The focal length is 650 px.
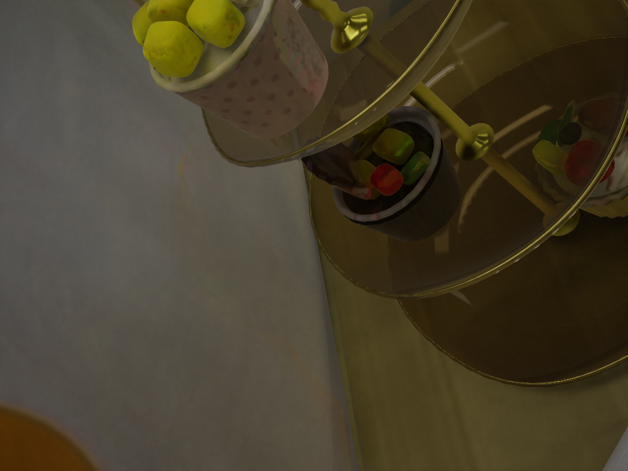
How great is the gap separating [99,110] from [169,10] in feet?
0.509

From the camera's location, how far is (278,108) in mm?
274

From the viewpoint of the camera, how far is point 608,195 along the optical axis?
37.1 centimetres

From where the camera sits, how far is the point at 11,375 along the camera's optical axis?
9.79 inches

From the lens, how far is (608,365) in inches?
13.08

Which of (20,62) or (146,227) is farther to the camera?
(146,227)

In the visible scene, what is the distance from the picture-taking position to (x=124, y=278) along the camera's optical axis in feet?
1.147

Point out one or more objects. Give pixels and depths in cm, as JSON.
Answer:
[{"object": "chocolate cupcake", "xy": [410, 183], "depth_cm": 32.1}]

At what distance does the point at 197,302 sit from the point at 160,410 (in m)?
0.098

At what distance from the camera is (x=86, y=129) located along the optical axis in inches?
14.65

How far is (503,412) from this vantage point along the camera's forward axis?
400mm

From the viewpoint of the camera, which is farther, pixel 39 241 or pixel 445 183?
pixel 445 183

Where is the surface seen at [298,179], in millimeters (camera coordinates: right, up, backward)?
(-15, 53, -621)

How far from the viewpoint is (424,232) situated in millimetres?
348

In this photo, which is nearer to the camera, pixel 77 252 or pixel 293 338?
pixel 77 252

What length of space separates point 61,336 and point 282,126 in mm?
132

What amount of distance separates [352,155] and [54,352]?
0.175 m

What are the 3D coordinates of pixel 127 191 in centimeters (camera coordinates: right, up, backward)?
(-11.0, 2.6, -38.4)
